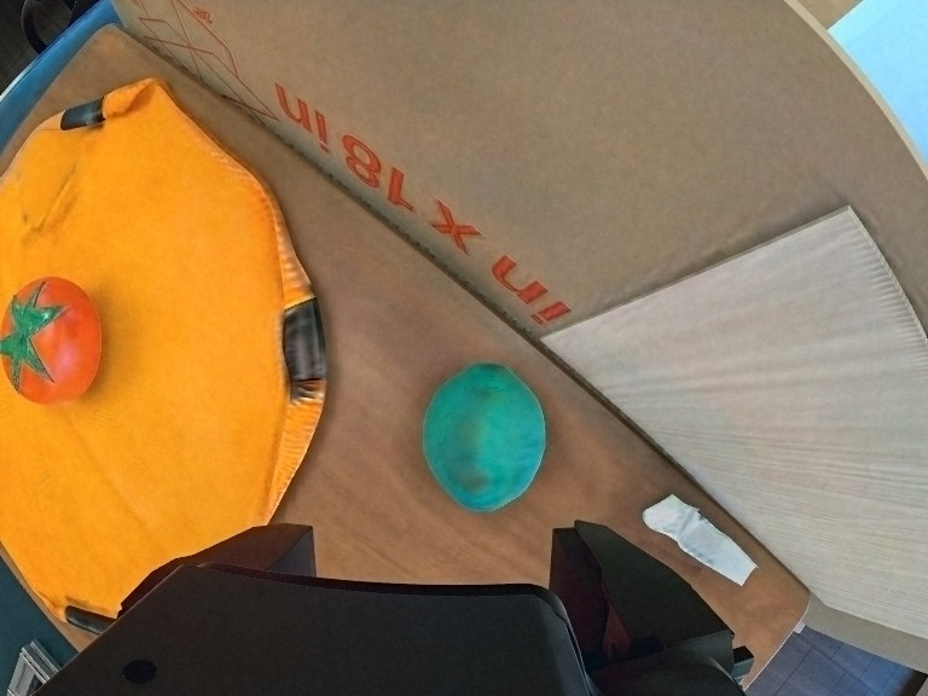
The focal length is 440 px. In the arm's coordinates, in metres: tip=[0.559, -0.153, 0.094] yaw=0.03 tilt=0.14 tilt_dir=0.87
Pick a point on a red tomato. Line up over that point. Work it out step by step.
Red tomato: at (38, 358)
Spot straight below the gripper: (427, 473)
Error right in the picture ≈ -0.165 m
Error up in the picture ≈ 0.046 m
Picture right, in the arm's axes = (cos(yaw), sin(yaw)) = (cos(0.03), sin(0.03)) = (1.000, 0.030)
Picture up, in the arm's axes = (-sin(yaw), cos(yaw)) = (-0.030, 1.000)
Move = error right × picture right + error up × picture up = -0.165 × (1.000, 0.030) + 0.046 × (-0.030, 1.000) = (-0.166, 0.041) m
Target = tip + move = (0.559, -0.153) + (-0.166, 0.041) = (0.393, -0.112) m
Length of the move = √((-0.166)² + 0.041²) = 0.171 m
Already lined up (within 0.02 m)? 0.171 ≥ 0.02, so no
